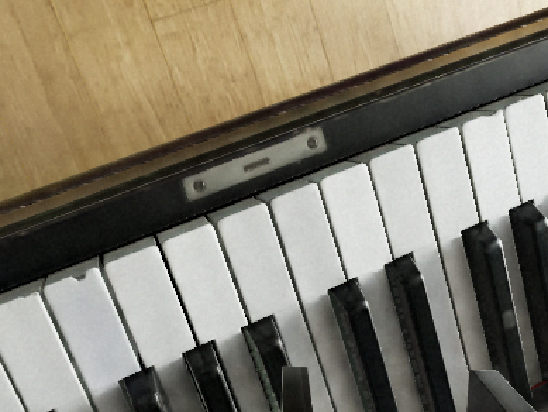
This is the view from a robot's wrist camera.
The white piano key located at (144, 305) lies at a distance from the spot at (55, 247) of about 4 centimetres.
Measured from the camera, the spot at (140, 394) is 22 centimetres away.
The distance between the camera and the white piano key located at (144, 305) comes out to 23 centimetres.
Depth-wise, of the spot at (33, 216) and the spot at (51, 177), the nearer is the spot at (33, 216).
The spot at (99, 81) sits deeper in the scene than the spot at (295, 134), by 66 centimetres.
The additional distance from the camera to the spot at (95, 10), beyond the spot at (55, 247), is 67 centimetres.
